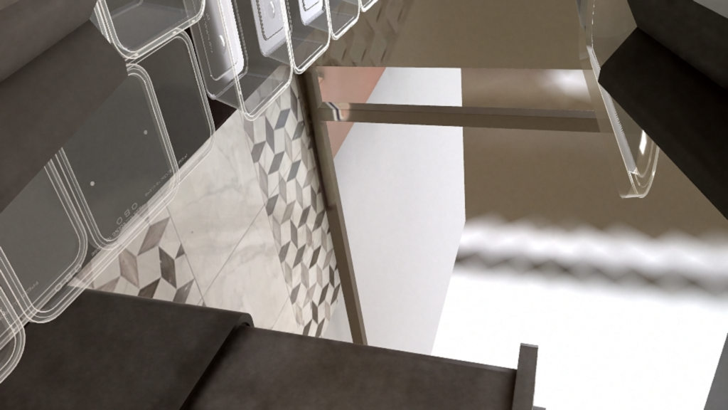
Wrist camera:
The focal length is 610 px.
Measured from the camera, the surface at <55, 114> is three inches away.
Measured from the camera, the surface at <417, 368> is twenty inches away.
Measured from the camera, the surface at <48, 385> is twenty inches away.
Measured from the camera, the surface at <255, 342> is twenty-one inches away.
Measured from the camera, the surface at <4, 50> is three inches away.
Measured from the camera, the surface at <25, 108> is three inches away.
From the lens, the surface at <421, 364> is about twenty inches away.
